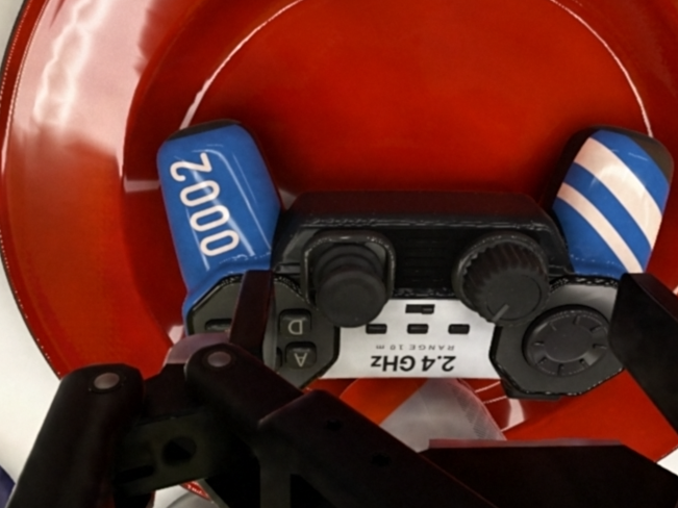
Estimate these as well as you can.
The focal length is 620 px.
> In this picture, how far from the camera is the spot at pixel <91, 408>? Give it in inches. Round it.
4 in
> For this image, determine the depth of the spot at pixel <521, 144>. Give it in inches. Round it.
8 in
> how far is it the spot at pixel <500, 51> to the spot at pixel <152, 24>
Give it in inches. Round it.
4 in
> does the spot at pixel <411, 427> exceed 3 in in distance from the camera
yes
> What distance separates the spot at pixel <510, 252> from the camera? Give it in inches. Round it.
7 in
> Between the spot at pixel <91, 408> and the spot at pixel <411, 427>, what's the distance? Give it in inches. Round it.
4 in
